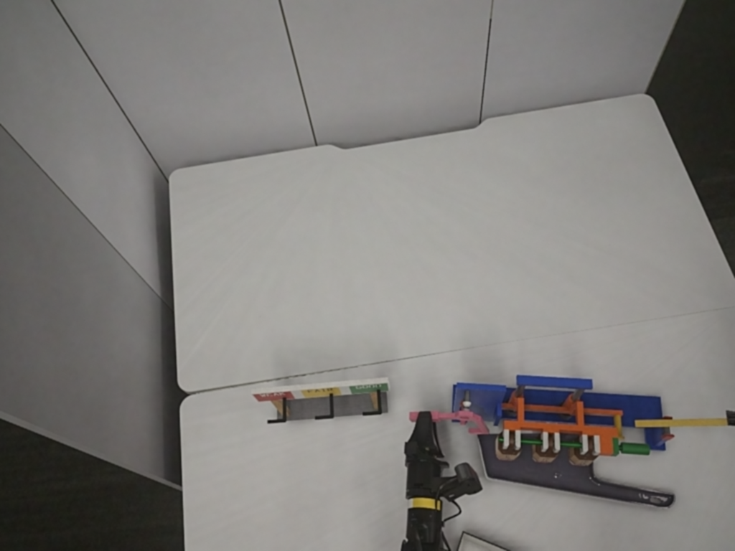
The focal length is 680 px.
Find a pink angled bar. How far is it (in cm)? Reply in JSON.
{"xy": [458, 415], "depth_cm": 114.7}
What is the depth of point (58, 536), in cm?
202.2
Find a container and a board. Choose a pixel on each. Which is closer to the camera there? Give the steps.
Container: pixel (573, 455), depth: about 116.7 cm
Board: pixel (353, 402), depth: about 135.0 cm
Compare the depths: 116.7 < 135.0
Answer: container
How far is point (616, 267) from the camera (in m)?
1.436
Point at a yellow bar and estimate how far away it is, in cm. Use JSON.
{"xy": [639, 424], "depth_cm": 119.4}
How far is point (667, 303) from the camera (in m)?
1.391
